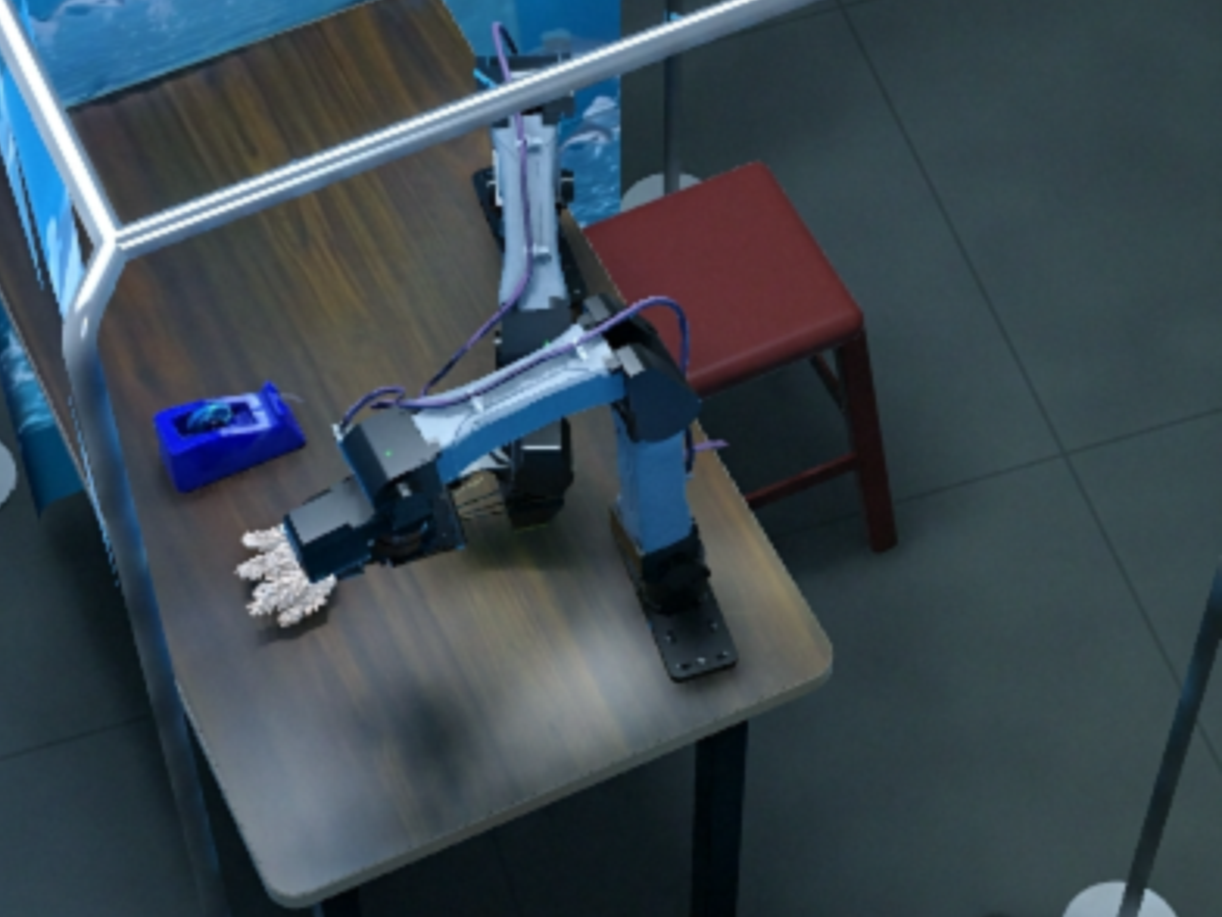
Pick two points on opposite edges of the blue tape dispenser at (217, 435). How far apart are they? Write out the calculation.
Physical size ≈ 13.7 cm
Edges: (162, 457), (289, 407)
Size in the image = √((289 − 162)² + (457 − 407)²) = 136 px
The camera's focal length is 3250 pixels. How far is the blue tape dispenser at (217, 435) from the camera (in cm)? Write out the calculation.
Distance = focal length × physical size / size in the image = 3250 × 13.7 / 136 = 327.4 cm
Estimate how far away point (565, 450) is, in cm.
302.9
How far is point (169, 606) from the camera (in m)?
3.220
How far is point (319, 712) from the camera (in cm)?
314.6
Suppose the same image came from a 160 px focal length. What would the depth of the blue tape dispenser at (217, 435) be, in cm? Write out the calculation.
Distance = focal length × physical size / size in the image = 160 × 13.7 / 136 = 16.1 cm
